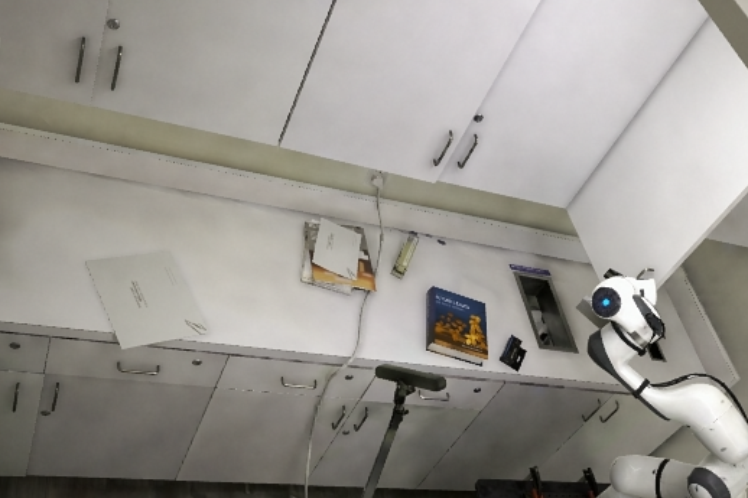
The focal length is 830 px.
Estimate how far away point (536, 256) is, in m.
3.100
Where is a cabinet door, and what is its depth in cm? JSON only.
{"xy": [566, 75], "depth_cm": 210.2}
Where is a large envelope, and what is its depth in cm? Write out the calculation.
Pixel: (152, 280)
Edge pixels: (106, 313), (184, 281)
Apparent span = sqrt((184 - 106)^2 + (313 - 281)^2) = 84 px
Physical span ≈ 24.0 cm
Distance from the camera = focal length * physical span / apparent span = 830 * 24.0 / 84 = 237.1 cm
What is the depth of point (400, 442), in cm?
283.5
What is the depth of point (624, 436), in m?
3.128
